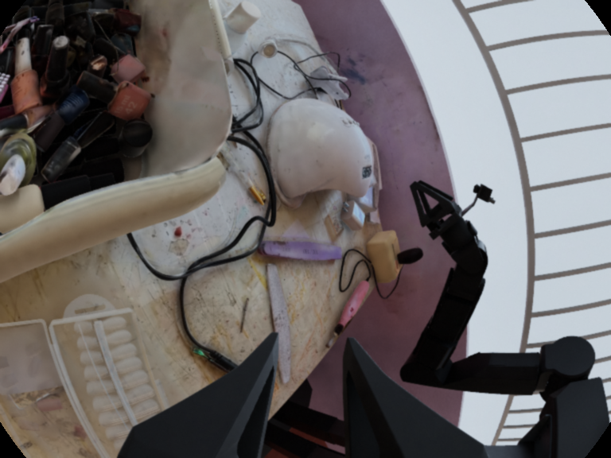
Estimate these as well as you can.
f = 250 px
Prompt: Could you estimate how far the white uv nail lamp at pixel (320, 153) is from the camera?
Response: about 31.1 centimeters

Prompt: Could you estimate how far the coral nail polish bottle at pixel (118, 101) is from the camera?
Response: about 14.9 centimeters

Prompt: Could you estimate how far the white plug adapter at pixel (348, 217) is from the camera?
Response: about 44.1 centimeters

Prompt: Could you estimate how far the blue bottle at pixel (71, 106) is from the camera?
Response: about 11.5 centimeters

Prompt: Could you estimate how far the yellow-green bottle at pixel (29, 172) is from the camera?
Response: about 8.6 centimeters

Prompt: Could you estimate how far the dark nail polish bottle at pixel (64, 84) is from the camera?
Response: about 10.5 centimeters

